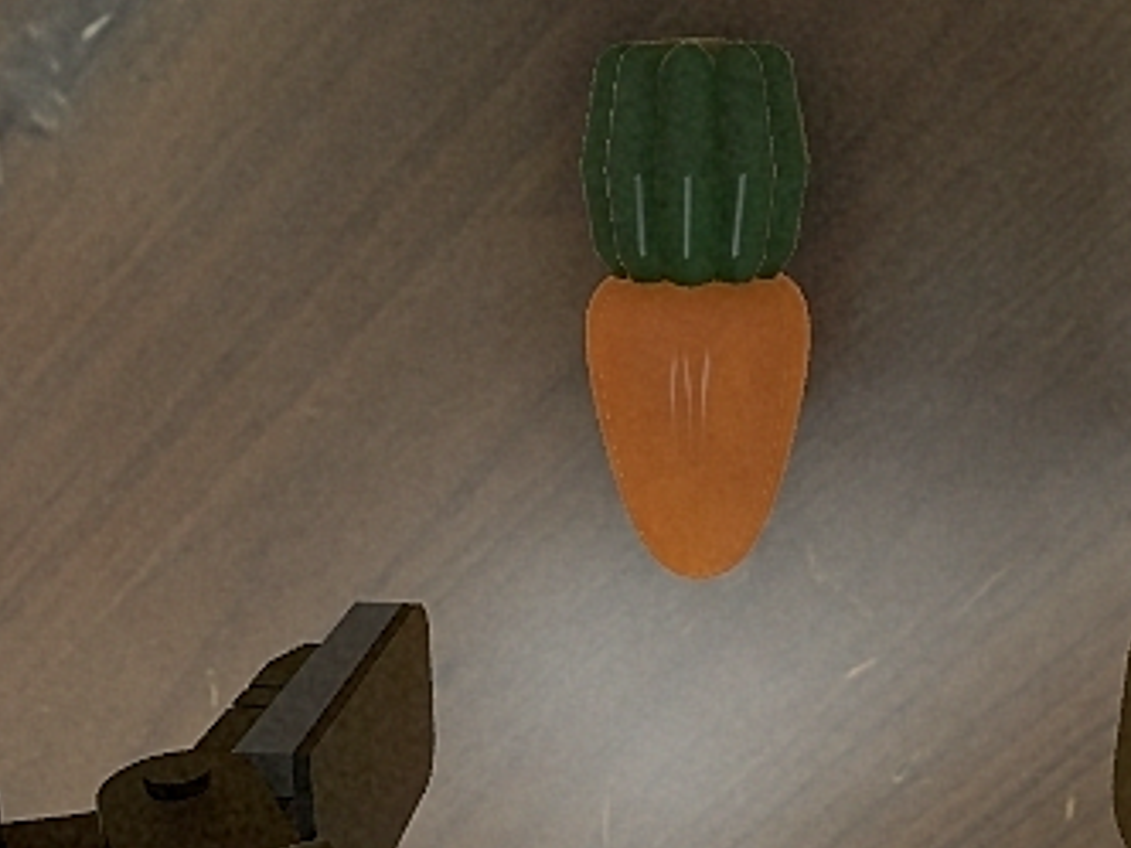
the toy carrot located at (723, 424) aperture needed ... 0.037 m
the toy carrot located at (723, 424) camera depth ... 0.231 m
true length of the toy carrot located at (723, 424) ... 0.091 m
